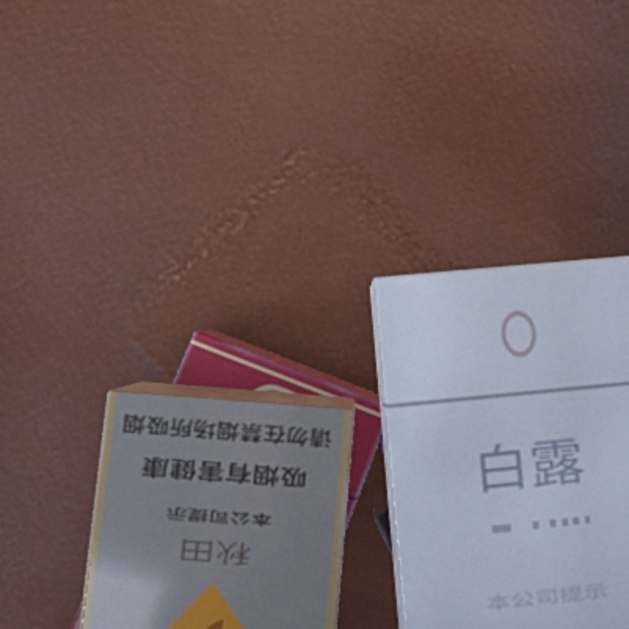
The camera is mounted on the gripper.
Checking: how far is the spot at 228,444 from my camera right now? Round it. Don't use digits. Fifteen centimetres.
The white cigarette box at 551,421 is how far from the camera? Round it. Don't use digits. Thirteen centimetres.
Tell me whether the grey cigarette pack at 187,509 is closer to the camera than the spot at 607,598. No.
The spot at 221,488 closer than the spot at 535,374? No.
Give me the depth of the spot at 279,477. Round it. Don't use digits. Fifteen centimetres.
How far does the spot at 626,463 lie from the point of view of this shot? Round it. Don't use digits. Thirteen centimetres.
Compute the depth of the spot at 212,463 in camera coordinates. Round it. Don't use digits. Fifteen centimetres.
